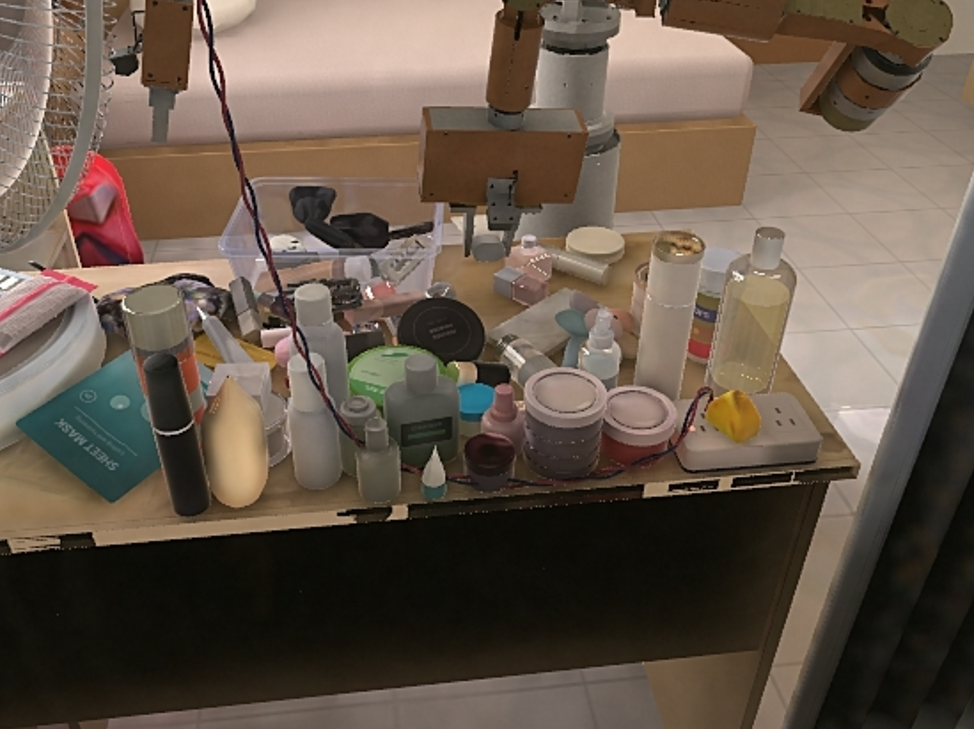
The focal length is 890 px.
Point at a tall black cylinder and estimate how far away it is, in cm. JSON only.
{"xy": [192, 478], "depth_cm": 74.1}
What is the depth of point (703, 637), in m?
0.97
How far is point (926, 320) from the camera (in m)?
0.75
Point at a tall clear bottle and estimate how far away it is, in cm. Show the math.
Location: (753, 339)
Edges: (717, 321), (784, 335)
Span in the image = √((784 − 717)² + (335 − 321)²) = 68 px
Real span ≈ 6.2 cm
Depth = focal length × real span ÷ span in the image = 890 × 6.2 ÷ 68 = 81.1 cm
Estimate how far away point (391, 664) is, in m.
0.94
